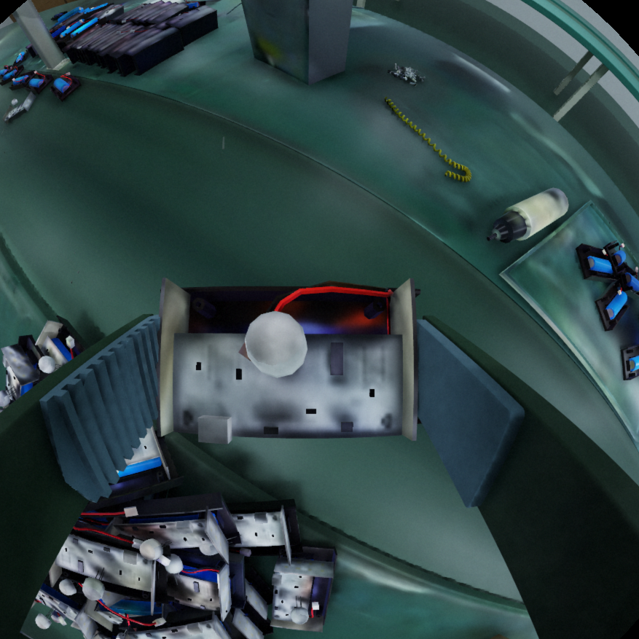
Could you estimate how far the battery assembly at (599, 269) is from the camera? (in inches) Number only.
10.8

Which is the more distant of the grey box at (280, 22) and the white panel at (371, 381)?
grey box

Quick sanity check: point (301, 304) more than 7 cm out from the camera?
Yes

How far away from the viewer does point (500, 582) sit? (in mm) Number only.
214

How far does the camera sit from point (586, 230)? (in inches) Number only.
12.2

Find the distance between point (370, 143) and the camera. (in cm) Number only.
28.1

